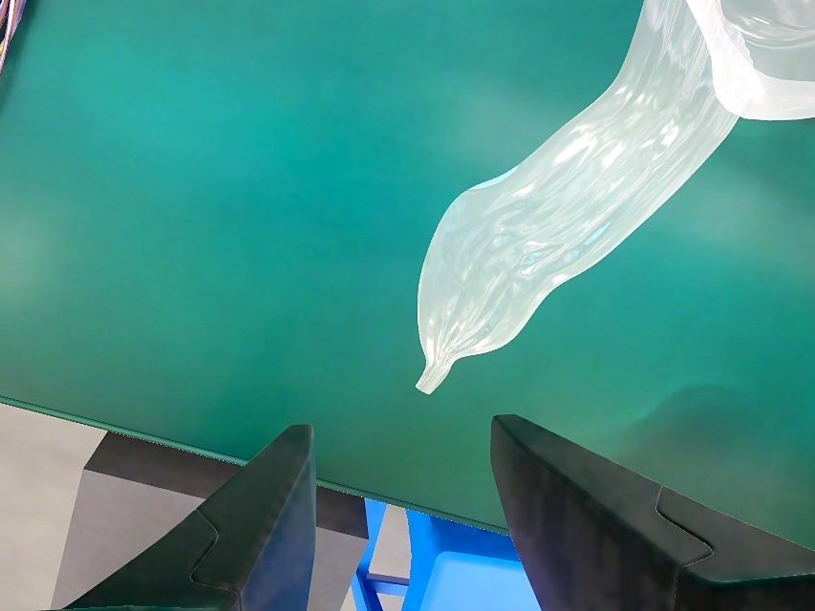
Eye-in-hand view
I need to move sideways to line up with the point at (732, 208), and the move is 6 inches to the right.
The point at (686, 361) lies to the gripper's right.
The scene depth at the point at (567, 282) is 10 inches.
The forward offset of the point at (686, 361) from the gripper's fingertips along the gripper's axis is 6 inches.
